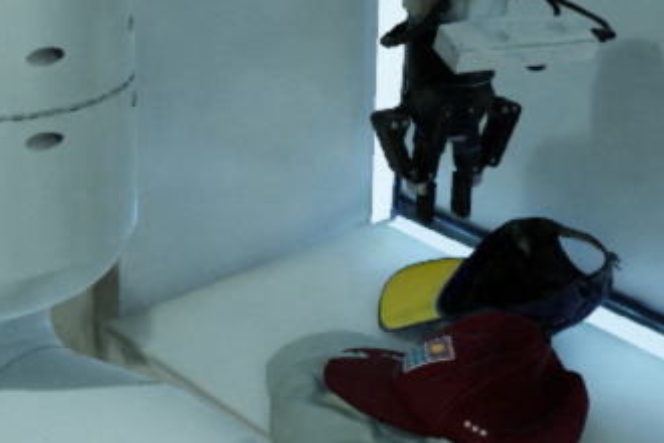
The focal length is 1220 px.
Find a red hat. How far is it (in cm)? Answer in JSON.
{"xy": [504, 357], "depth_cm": 123.8}
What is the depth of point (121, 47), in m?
0.485
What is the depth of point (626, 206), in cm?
144.1
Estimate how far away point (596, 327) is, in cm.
149.0
